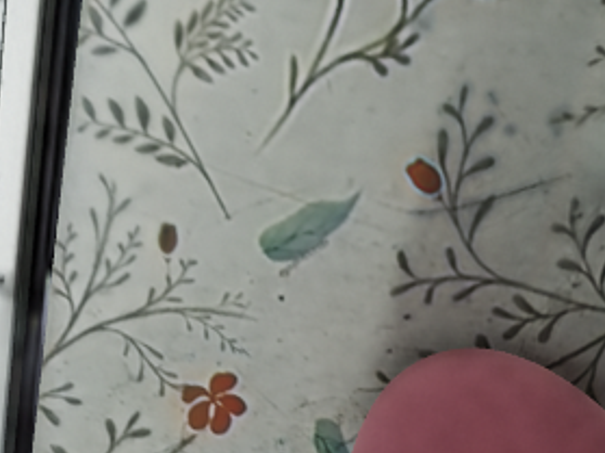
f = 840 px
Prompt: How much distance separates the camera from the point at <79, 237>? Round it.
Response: Approximately 23 centimeters

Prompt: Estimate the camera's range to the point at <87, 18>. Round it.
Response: Approximately 22 centimeters

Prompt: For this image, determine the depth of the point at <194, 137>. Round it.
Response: Approximately 22 centimeters

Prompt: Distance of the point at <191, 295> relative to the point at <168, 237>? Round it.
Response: Approximately 2 centimeters

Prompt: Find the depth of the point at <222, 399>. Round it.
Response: Approximately 24 centimeters

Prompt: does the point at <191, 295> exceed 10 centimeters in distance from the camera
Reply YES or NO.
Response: YES

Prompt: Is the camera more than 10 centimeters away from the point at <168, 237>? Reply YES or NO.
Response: YES

